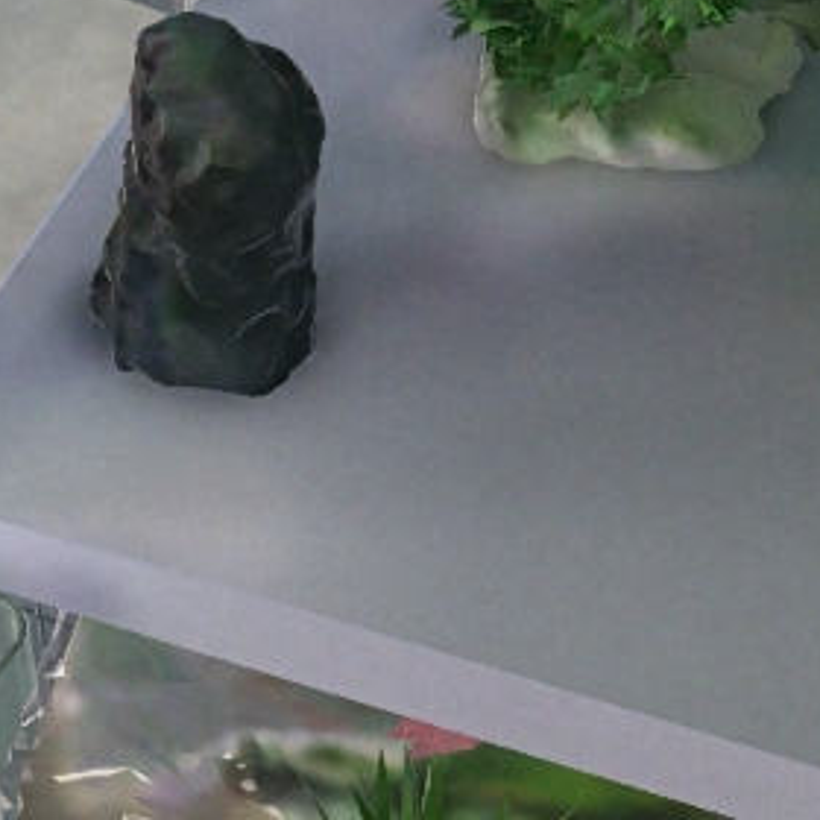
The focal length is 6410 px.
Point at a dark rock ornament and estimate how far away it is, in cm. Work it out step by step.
Location: (226, 203)
Opposite edges: (120, 188), (313, 220)
Span in pixels = √((313 - 120)² + (220 - 188)²) = 196 px
True span ≈ 5.5 cm
Distance from the camera = focal length × true span / span in pixels = 6410 × 5.5 / 196 = 179.9 cm
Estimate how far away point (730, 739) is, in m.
1.701
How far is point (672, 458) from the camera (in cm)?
177.4
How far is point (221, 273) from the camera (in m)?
1.757
